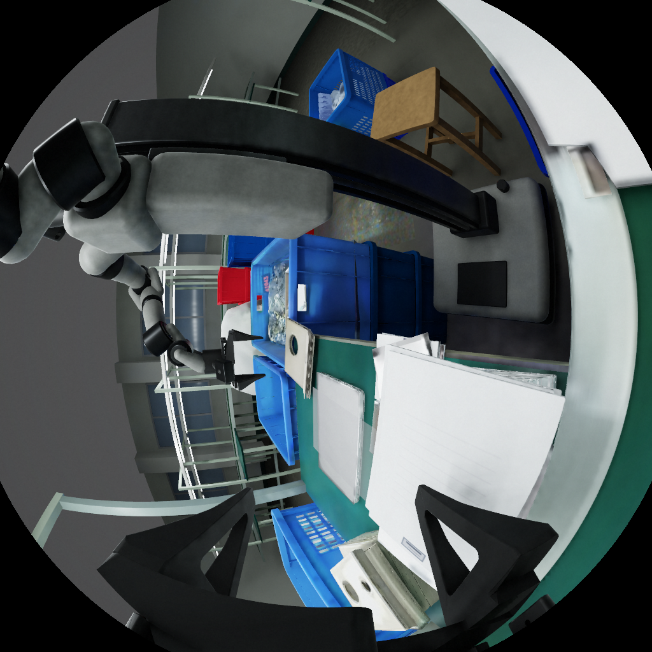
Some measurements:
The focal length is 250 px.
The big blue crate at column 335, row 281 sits 782 mm from the camera.
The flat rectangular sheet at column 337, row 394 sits 463 mm from the camera.
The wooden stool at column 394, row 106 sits 617 mm from the camera.
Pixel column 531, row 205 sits 509 mm from the camera.
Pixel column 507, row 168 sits 687 mm from the camera.
